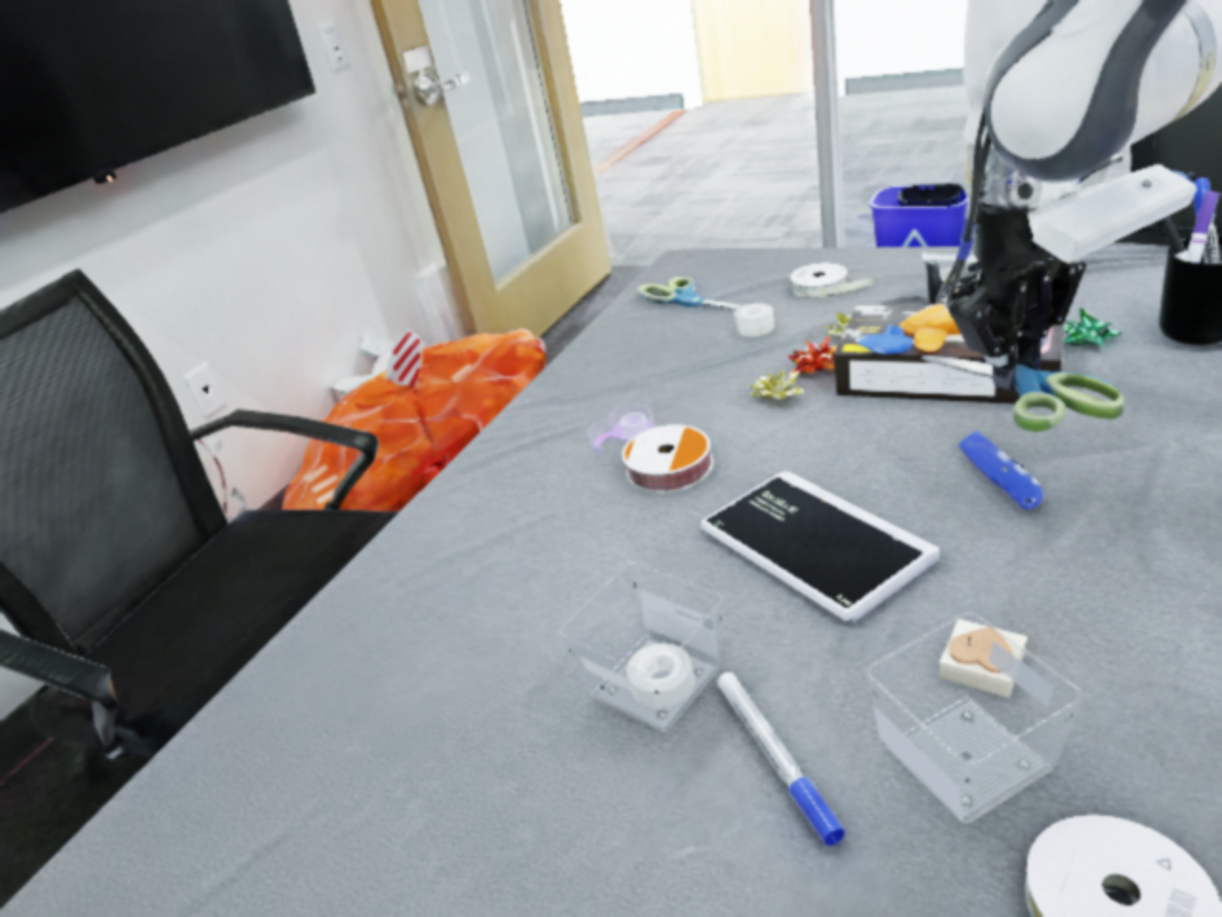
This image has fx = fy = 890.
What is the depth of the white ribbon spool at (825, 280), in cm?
128.1
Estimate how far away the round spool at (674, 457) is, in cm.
97.4
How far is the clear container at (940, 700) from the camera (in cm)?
61.1
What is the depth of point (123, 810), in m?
0.73
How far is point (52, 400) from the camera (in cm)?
135.7
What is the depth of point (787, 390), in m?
1.10
